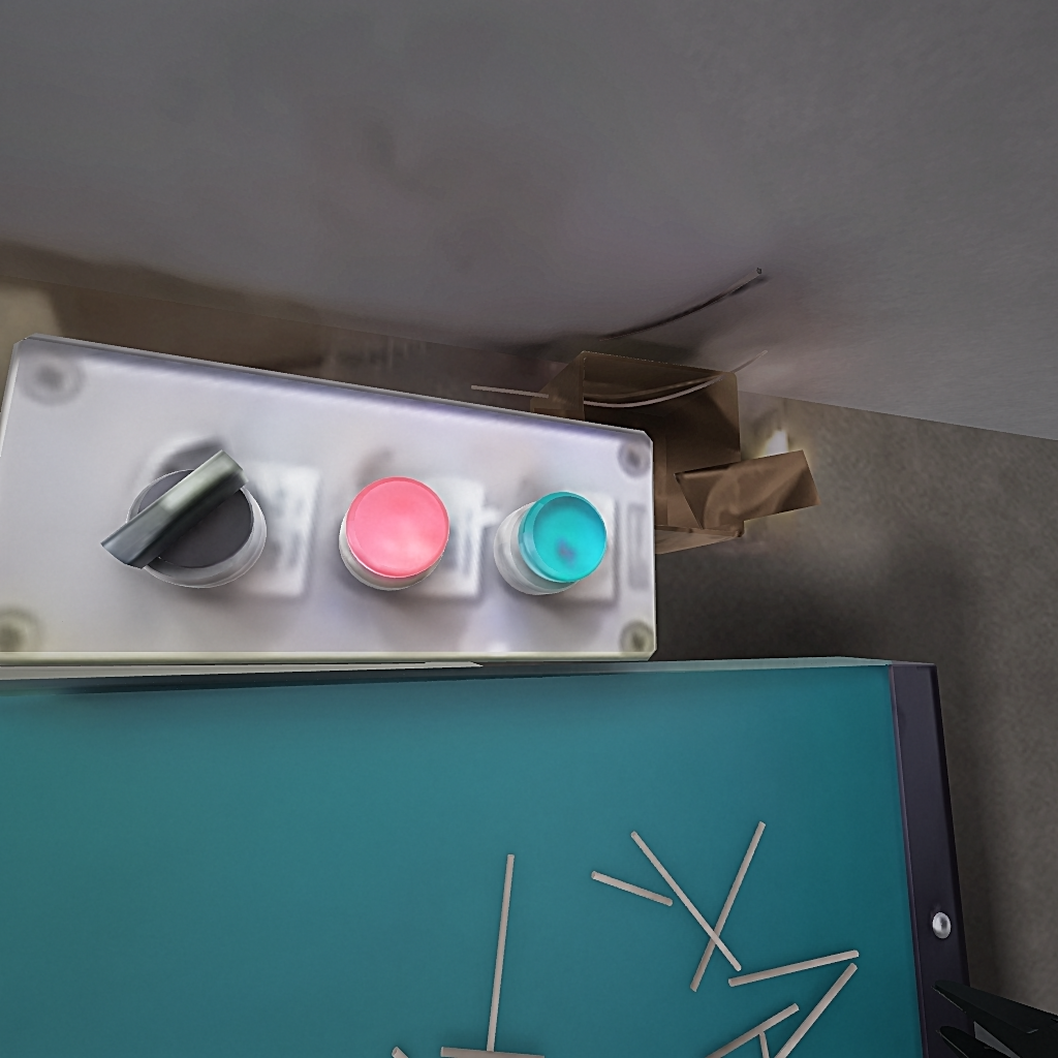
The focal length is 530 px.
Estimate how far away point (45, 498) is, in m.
0.121
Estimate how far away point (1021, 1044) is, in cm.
14.1
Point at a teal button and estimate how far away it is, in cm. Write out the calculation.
Pixel: (545, 533)
Opposite edges: (562, 491), (562, 581)
Size in the image = 581 − 491 = 90 px
Actual size ≈ 2.4 cm
Distance from the camera = focal length × actual size ÷ size in the image = 530 × 2.4 ÷ 90 = 14.1 cm
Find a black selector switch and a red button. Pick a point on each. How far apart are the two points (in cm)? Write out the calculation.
Black selector switch: at (206, 497), depth ≈ 10.9 cm
Red button: at (394, 512), depth ≈ 12.6 cm
Offset in the image plane ≈ 3.4 cm
Depth offset = 12.6 − 10.9 = 1.7 cm
Total distance = √(offset in the image plane² + depth offset²) = √(3.4² + 1.7²) = 3.8 cm
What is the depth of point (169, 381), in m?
0.134
